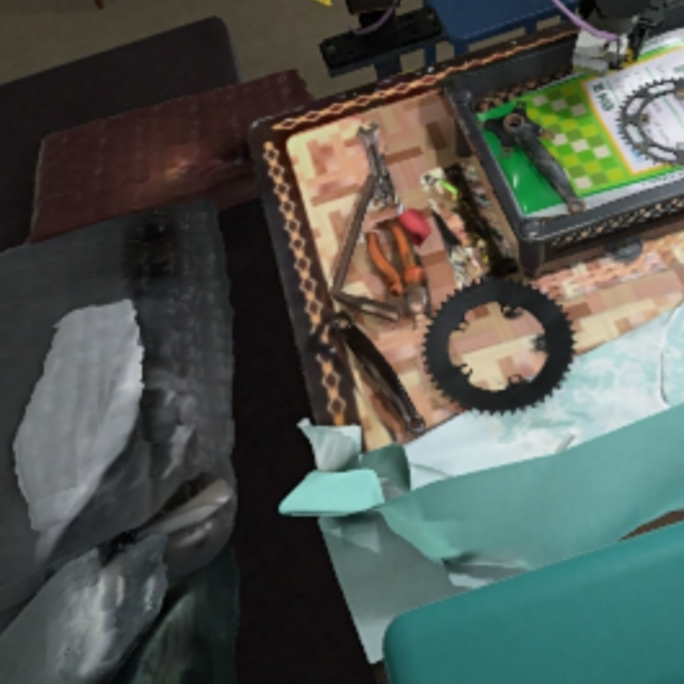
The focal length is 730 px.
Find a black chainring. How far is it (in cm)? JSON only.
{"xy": [507, 398], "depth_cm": 85.0}
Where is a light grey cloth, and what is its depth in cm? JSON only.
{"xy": [91, 349], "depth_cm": 112.5}
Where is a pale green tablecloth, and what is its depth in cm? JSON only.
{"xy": [434, 504], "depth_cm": 66.1}
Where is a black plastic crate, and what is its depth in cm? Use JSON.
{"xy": [530, 238], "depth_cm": 84.4}
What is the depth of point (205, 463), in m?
1.047
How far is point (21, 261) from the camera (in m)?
1.343
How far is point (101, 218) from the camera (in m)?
1.344
